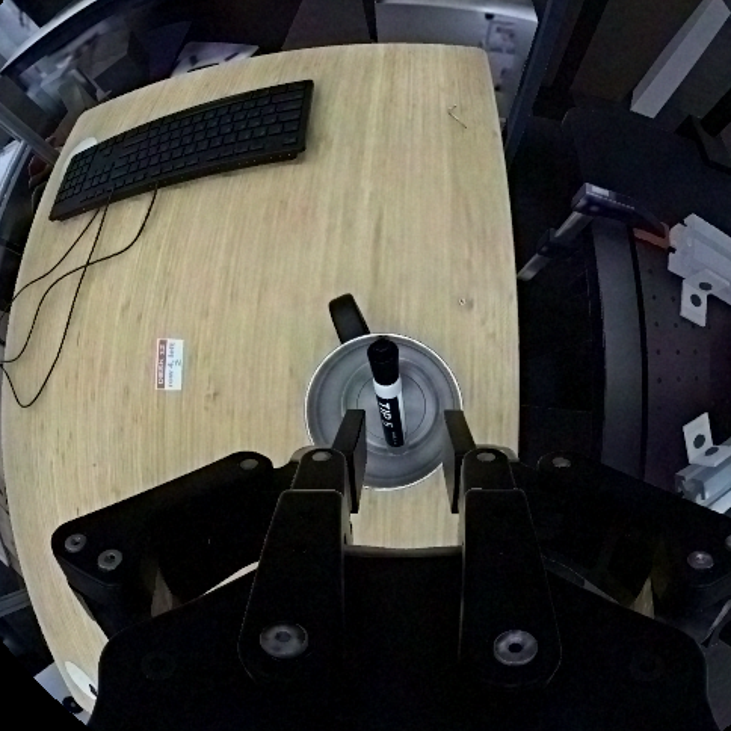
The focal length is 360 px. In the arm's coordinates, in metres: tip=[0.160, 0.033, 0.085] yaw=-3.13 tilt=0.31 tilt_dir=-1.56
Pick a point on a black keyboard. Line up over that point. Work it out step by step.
Black keyboard: at (191, 156)
Spot straight below the gripper: (406, 412)
Offset right in the picture: about -0.256 m
Offset up in the picture: about 0.274 m
Picture right, in the arm's axes = (cos(yaw), sin(yaw)) = (cos(-3.13), sin(-3.13)) = (-1.000, -0.012)
Picture up, in the arm's axes = (-sin(yaw), cos(yaw)) = (0.012, -1.000)
Move = offset right * picture right + offset up * picture up = -0.256 * (-1.000, -0.012) + 0.274 * (0.012, -1.000) = (0.259, -0.271) m
Goal = tip + move = (0.160, 0.033) + (0.259, -0.271) = (0.419, -0.238) m
Length of the move = sqrt(0.259^2 + (-0.271)^2) = 0.375 m
Lined up before moving (within 0.02 m)? 0.375 >= 0.02, so no
